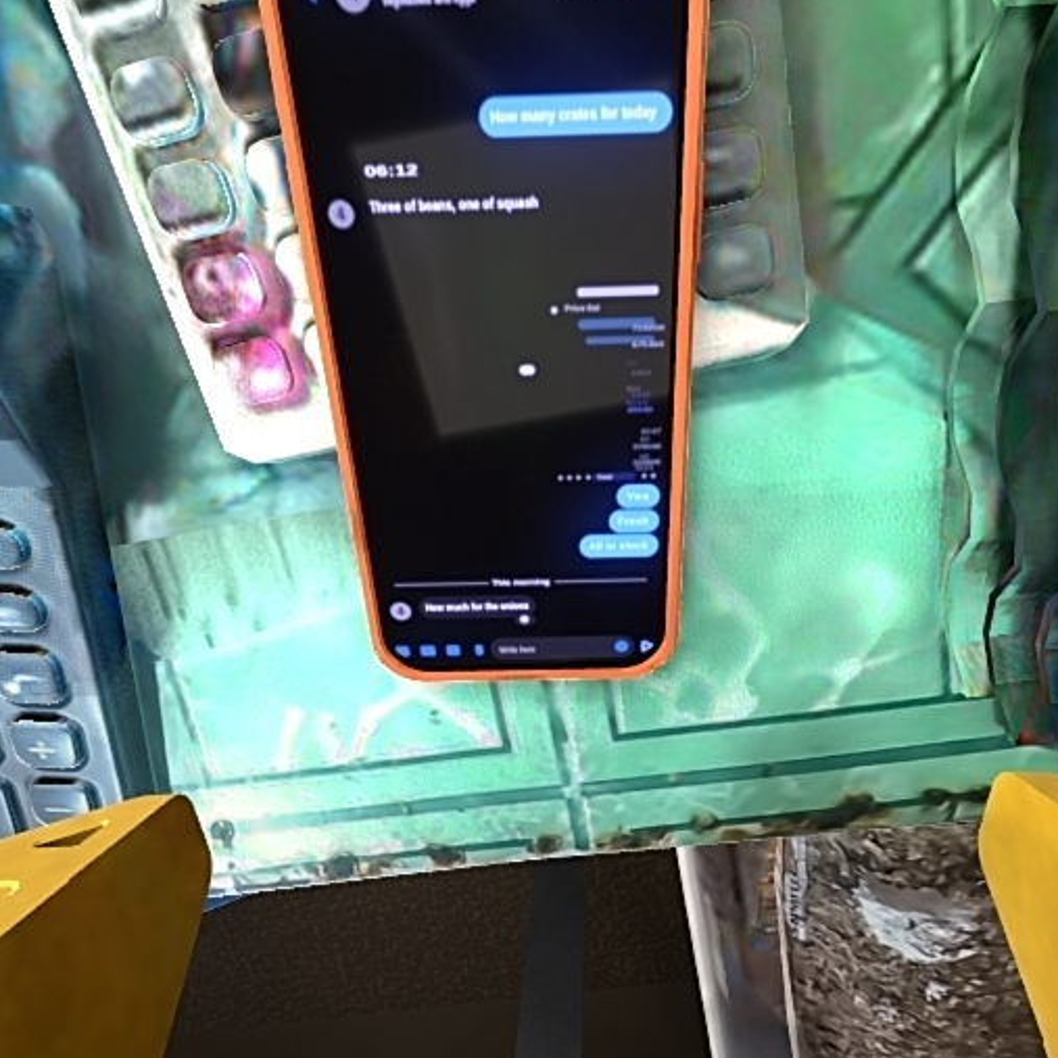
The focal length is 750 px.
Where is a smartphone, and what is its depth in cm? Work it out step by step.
Location: (474, 130)
Edges: (307, 275), (698, 260)
Size in pixels = √((698 - 307)² + (275 - 260)²) = 391 px
Real size ≈ 7.7 cm
Distance = focal length × real size / size in pixels = 750 × 7.7 / 391 = 14.8 cm
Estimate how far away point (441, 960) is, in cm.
124.1
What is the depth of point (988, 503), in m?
0.167
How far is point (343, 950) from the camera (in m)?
1.241
